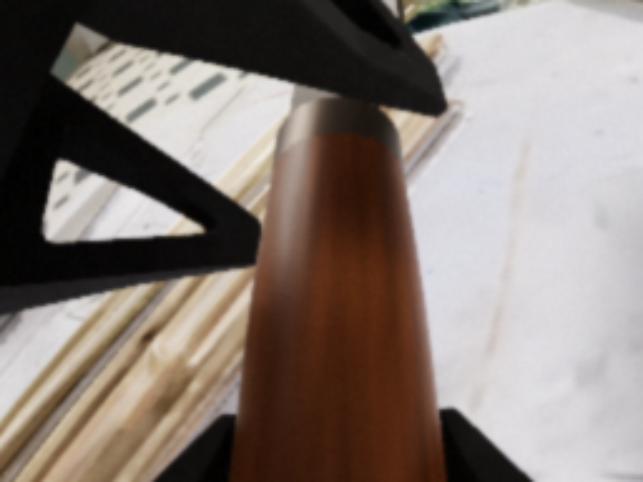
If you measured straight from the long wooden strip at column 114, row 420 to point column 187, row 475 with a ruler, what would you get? approx 205 mm
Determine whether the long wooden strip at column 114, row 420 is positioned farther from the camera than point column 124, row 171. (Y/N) Y
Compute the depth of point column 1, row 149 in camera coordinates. 83 mm, roughly.
